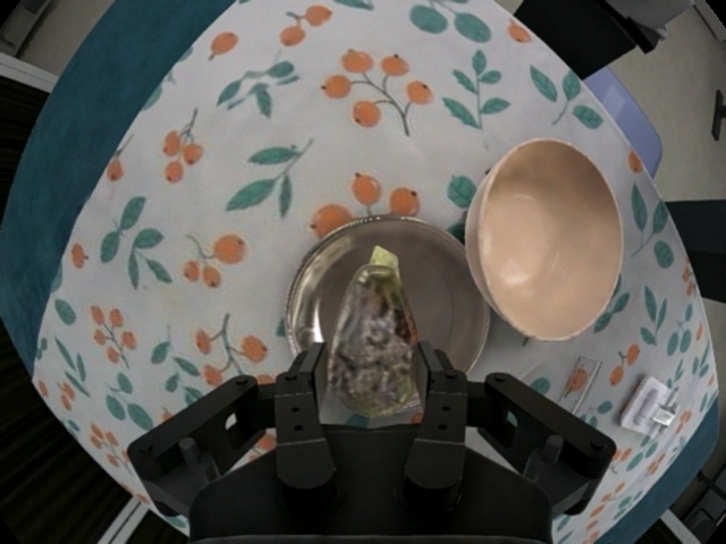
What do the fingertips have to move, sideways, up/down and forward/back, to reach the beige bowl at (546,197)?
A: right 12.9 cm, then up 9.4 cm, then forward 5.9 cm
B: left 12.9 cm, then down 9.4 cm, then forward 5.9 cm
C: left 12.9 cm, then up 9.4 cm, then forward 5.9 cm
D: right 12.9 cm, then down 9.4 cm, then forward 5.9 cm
A
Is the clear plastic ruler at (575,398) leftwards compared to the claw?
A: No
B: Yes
A
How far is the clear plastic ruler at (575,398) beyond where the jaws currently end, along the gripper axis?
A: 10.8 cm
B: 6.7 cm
B
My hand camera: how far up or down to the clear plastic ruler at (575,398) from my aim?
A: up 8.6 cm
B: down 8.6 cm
B
